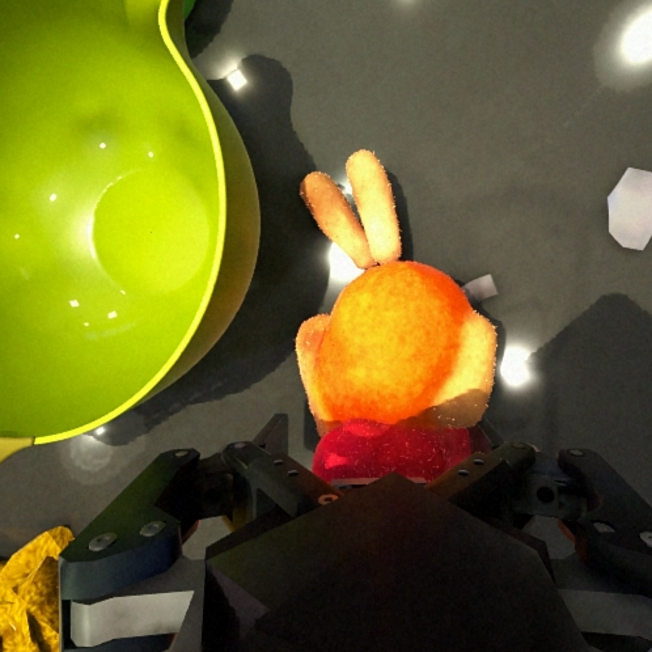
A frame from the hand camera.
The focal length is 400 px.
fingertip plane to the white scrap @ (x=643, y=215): 1.1 cm.
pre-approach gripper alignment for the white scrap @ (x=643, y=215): Right 14.0 cm and up 10.8 cm.
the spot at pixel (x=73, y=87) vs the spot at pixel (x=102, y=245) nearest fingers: The spot at pixel (x=102, y=245).
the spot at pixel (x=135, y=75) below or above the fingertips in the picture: Above.
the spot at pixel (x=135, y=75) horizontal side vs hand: Left.
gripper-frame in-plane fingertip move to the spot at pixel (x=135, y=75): Left 12.6 cm and up 18.0 cm.
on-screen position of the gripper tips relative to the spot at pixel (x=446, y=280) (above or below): Below.
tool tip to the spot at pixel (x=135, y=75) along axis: 0.7 cm.
